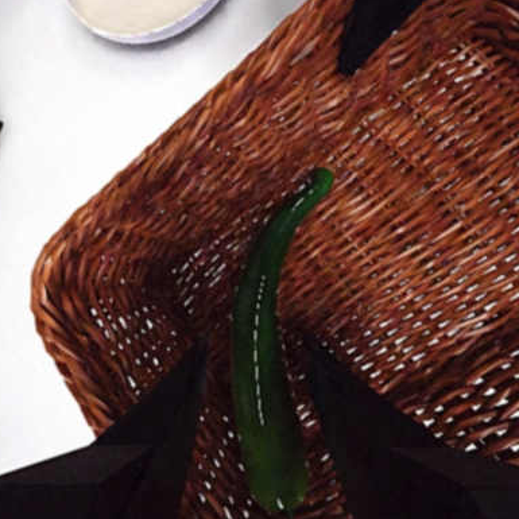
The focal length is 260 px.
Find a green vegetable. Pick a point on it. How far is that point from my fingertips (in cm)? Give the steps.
Where the fingertips would meet: pixel (255, 343), depth ≈ 11.9 cm
Green vegetable: pixel (259, 391), depth ≈ 10.9 cm
Ahead = object depth - fingertip depth = 10.9 - 11.9 = -1.0 cm
Right of the fingertips ≈ 0.1 cm
Down from the fingertips ≈ 1.7 cm
Total distance = √(ahead² + right² + down²) = √((-1.0)² + 0.1² + 1.7²) = 2.0 cm
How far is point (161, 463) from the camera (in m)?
0.062
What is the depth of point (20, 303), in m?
0.271
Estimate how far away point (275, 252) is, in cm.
11.8
